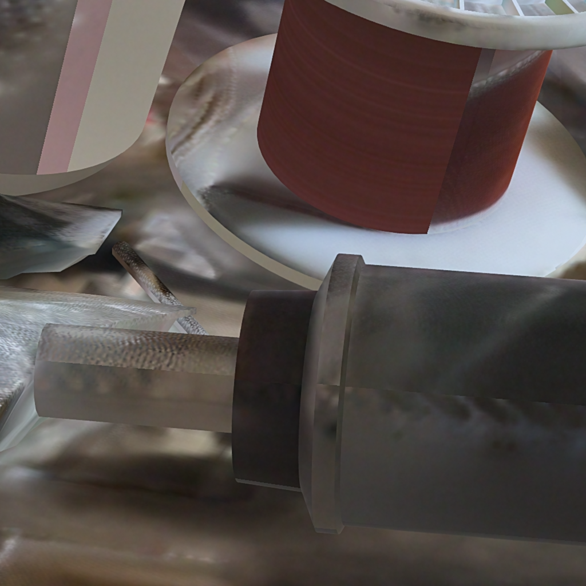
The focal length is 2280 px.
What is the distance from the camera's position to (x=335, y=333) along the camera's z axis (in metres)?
0.490

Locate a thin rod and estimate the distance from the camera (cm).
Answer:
(160, 292), 60.3 cm

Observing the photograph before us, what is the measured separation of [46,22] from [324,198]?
0.293 feet

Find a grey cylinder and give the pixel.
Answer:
[416, 378]

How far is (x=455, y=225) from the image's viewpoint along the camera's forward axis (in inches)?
24.89

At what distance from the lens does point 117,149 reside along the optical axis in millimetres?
661

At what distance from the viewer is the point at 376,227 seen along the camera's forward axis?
62.6 cm

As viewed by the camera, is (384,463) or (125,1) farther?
(125,1)

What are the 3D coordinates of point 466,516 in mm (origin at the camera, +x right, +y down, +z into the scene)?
(38, 49, 497)

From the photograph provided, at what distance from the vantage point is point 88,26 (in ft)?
2.025

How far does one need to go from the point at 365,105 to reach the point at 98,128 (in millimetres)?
86

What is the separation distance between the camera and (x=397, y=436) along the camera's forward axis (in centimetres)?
48.8

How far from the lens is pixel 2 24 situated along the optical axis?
2.001 feet

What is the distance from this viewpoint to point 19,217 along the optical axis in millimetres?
622

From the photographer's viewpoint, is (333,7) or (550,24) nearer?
(550,24)

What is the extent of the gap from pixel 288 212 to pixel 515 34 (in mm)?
99

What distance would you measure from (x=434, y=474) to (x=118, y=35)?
19.1 cm

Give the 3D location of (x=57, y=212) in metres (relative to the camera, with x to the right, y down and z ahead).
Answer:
(-0.065, -0.022, 0.630)

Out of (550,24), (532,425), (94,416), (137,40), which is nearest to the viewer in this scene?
(532,425)
